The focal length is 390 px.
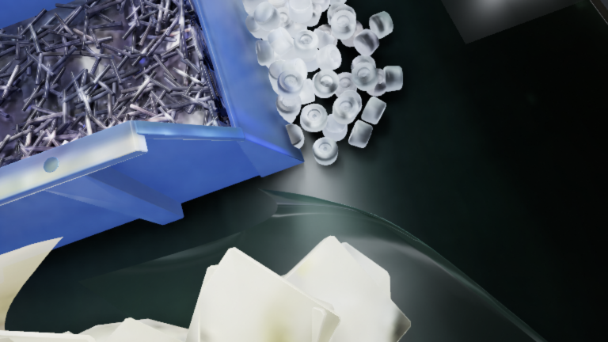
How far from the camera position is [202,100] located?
6.67 inches

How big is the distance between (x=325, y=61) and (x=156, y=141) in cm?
9.9

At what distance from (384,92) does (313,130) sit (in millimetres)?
44

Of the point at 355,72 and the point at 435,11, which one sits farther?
the point at 435,11

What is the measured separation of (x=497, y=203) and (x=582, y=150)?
49mm

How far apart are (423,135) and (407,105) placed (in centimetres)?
1.8

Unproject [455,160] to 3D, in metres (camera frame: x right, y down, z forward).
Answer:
(0.074, -0.005, 0.189)

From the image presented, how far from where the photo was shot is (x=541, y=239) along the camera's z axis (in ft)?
0.57

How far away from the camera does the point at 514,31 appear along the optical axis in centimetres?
20.4

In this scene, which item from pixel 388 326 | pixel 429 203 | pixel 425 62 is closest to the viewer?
pixel 388 326

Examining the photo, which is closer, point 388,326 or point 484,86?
point 388,326

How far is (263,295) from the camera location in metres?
0.12

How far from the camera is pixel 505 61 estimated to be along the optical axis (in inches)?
7.87

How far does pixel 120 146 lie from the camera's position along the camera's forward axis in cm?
11.7

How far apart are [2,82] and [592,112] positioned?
0.939ft

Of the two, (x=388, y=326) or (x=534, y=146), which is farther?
(x=534, y=146)

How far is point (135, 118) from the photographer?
0.18 meters

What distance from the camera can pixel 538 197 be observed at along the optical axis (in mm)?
179

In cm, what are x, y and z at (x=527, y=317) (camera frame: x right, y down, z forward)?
(9.6, 6.3, 16.6)

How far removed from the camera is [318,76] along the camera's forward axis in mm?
190

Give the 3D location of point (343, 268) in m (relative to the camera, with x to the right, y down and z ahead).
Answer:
(0.016, 0.038, 0.152)

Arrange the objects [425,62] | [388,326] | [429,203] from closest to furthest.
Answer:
[388,326] < [429,203] < [425,62]
